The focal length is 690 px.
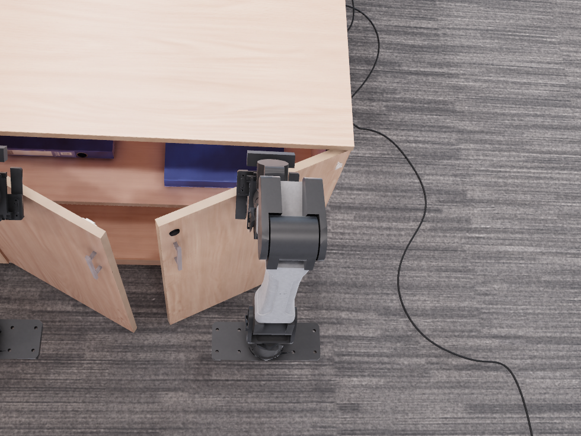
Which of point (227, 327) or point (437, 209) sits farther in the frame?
point (437, 209)

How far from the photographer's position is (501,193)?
8.174 ft

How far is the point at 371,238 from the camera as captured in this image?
2357mm

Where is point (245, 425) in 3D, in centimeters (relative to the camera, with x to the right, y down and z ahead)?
(-13.6, 62.1, 207.1)

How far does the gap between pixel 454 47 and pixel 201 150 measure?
4.395ft

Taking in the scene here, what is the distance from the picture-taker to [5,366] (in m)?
2.046

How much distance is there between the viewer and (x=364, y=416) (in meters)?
2.128

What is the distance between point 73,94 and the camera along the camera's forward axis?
142.5 cm

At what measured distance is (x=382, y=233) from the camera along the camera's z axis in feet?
7.774

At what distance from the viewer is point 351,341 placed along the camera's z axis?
7.256 feet

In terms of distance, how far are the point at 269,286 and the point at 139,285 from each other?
4.093ft

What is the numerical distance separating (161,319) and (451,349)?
3.074 feet

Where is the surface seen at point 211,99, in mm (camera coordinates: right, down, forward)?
(-166, -250, 1462)

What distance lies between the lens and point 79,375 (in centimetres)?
206.4

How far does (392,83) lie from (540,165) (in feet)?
2.055

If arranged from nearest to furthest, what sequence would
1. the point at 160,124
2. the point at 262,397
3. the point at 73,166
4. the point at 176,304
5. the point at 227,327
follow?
the point at 227,327 → the point at 160,124 → the point at 73,166 → the point at 176,304 → the point at 262,397

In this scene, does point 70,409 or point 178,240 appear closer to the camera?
point 178,240

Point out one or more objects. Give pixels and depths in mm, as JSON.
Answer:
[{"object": "cabinet door", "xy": [81, 268], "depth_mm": 1664}]
